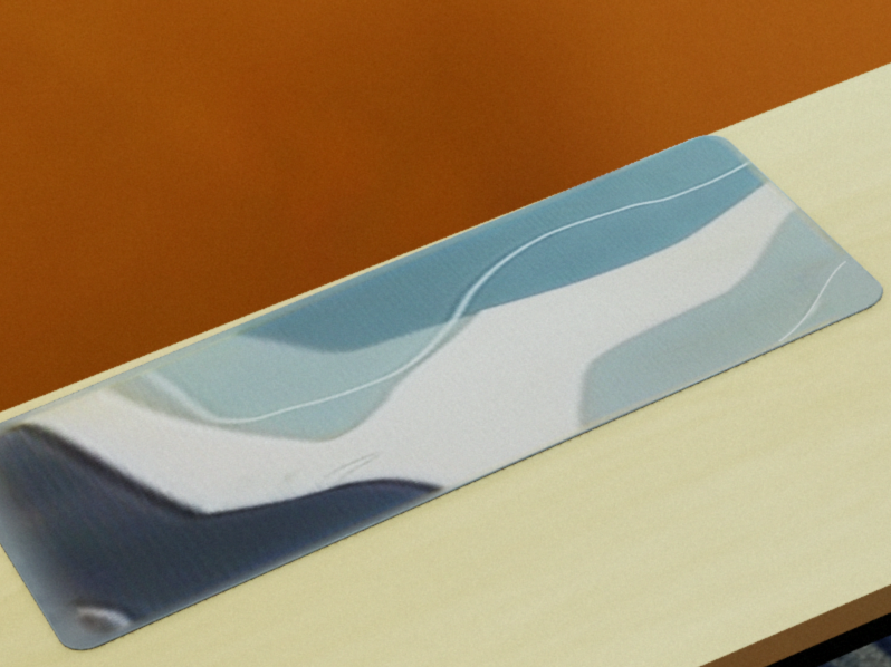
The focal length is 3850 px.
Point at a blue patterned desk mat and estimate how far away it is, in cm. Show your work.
Position in the image: (370, 416)
Endpoints: (5, 554), (798, 205)
Apparent size = √((798 - 5)² + (554 - 205)²) = 866 px
Real size ≈ 68.9 cm
Distance = focal length · real size / apparent size = 3850 · 68.9 / 866 = 306.3 cm
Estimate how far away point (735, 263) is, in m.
3.048
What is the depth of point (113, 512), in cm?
292.6
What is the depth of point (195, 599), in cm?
283.0
